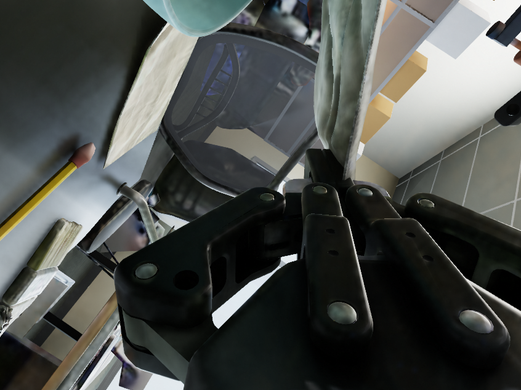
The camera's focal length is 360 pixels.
Q: Q: how far are the fingertips from the table @ (95, 342) (metres)? Just the number.
A: 0.39
Q: How long is a straight line from the fingertips to the yellow pencil (metres)? Just the number.
A: 0.19
Q: Which way, and how far, should the hand shift sideways to be centered on the paint brush @ (28, 280) (metres)? Just the number. Positive means right.
A: -0.23
